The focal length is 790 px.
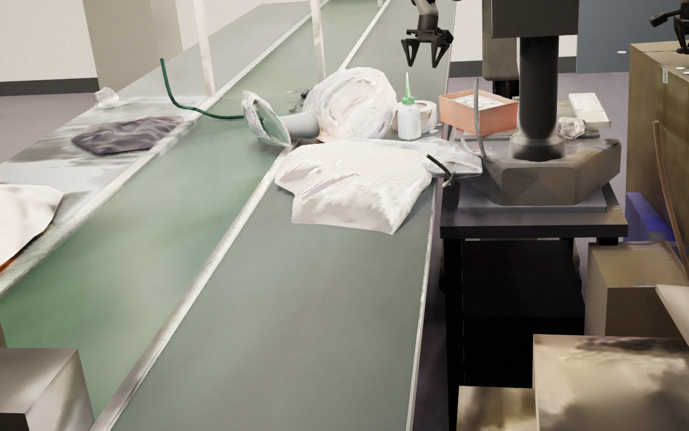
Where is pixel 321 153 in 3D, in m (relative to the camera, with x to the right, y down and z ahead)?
(-0.057, -0.149, 1.916)

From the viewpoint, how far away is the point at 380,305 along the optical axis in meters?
1.323

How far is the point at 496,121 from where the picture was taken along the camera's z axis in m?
2.032

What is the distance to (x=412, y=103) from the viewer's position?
213.3 cm

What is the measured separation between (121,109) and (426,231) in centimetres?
153.0

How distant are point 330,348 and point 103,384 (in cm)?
33.9

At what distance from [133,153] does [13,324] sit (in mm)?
947

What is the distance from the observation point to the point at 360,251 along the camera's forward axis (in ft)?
4.998

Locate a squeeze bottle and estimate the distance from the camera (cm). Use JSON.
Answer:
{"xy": [410, 117], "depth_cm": 213.0}

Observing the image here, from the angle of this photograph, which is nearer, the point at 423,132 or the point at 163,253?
the point at 163,253

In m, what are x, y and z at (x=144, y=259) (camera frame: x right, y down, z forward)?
(-0.396, 0.087, 1.567)

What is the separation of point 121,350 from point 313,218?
554 millimetres

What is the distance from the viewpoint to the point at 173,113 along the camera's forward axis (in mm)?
2616

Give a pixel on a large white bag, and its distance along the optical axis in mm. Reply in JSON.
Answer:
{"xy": [325, 108], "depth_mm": 2110}

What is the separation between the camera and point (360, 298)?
1.353m

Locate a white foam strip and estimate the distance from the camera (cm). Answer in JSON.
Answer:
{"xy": [584, 102], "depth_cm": 217.9}

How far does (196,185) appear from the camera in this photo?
1.946 m

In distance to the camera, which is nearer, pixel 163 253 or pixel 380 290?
pixel 380 290

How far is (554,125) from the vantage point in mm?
1762

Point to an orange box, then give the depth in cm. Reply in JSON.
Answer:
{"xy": [498, 115], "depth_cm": 202.8}

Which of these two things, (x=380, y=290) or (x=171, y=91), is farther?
(x=171, y=91)
